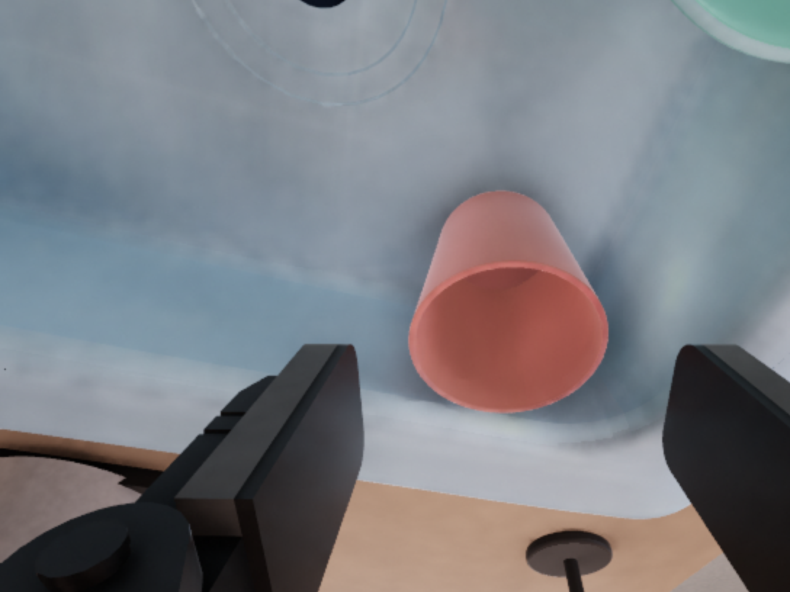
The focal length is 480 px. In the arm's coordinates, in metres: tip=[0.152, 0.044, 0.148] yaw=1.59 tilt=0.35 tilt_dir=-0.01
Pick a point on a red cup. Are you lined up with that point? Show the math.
Red cup: pixel (543, 322)
Spot straight below the gripper: (497, 197)
Error right in the picture ≈ 0.012 m
Error up in the picture ≈ -0.027 m
Picture right, in the arm's axes = (cos(yaw), sin(yaw)) = (cos(1.59), sin(1.59)) = (-0.019, 1.000)
Picture up, in the arm's axes = (-sin(yaw), cos(yaw)) = (-1.000, -0.019)
Move = error right × picture right + error up × picture up = 0.012 × (-0.019, 1.000) + (-0.027) × (-1.000, -0.019) = (0.027, 0.013) m
Goal = tip + move = (0.152, 0.044) + (0.027, 0.013) = (0.179, 0.057) m
Length of the move = √(0.027² + 0.013²) = 0.030 m
Lined up (within 0.02 m)? 0.030 ≥ 0.02, so no
